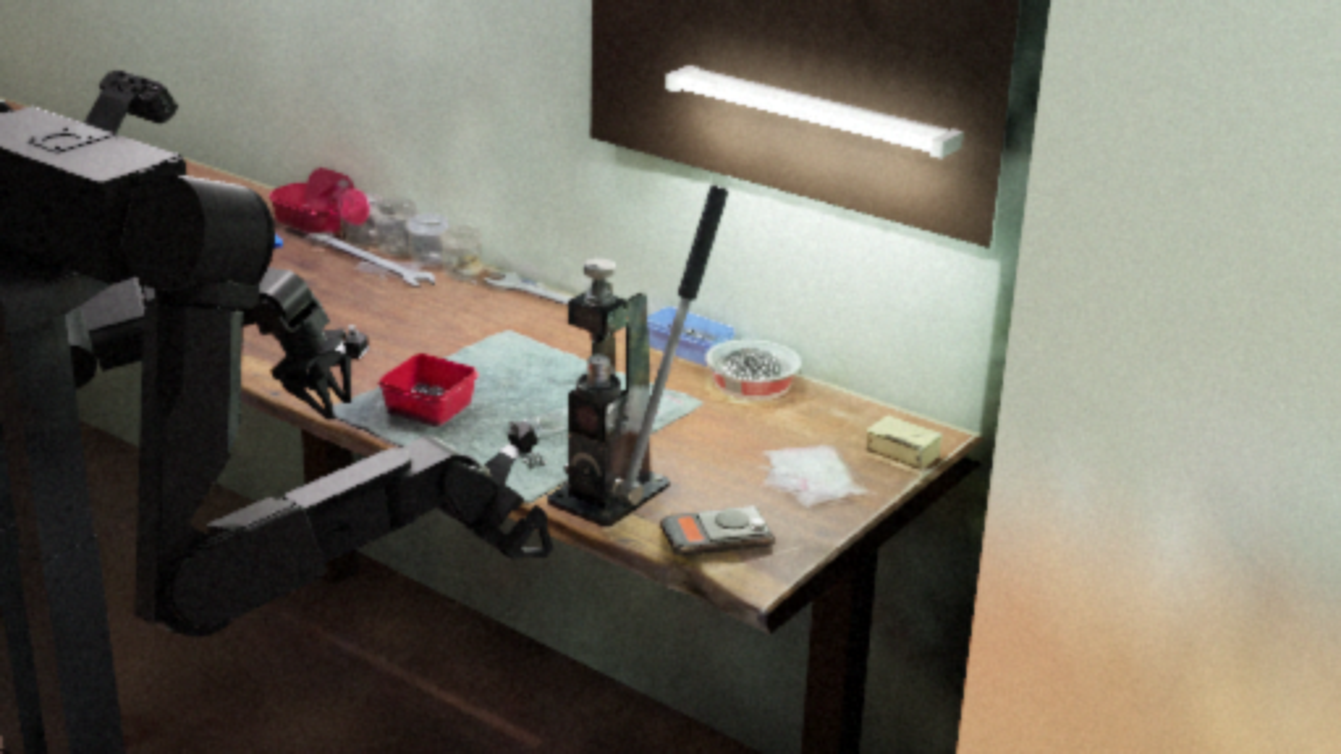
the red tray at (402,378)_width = 14 cm
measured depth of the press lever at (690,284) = 243 cm
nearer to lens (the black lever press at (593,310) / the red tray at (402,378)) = the black lever press
